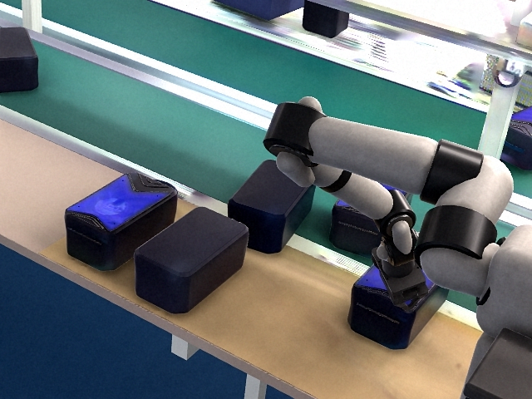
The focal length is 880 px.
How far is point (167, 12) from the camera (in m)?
3.13
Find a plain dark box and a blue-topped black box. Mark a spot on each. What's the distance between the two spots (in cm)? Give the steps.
Plain dark box: at (170, 279), depth: about 170.4 cm
Blue-topped black box: at (109, 243), depth: about 179.5 cm
Difference across the image: about 15.0 cm
Depth difference = 179.5 - 170.4 = 9.1 cm
Total distance = sqrt(difference across the image^2 + depth difference^2) = sqrt(15.0^2 + 9.1^2) = 17.5 cm
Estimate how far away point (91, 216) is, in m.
1.82
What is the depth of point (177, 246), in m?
1.76
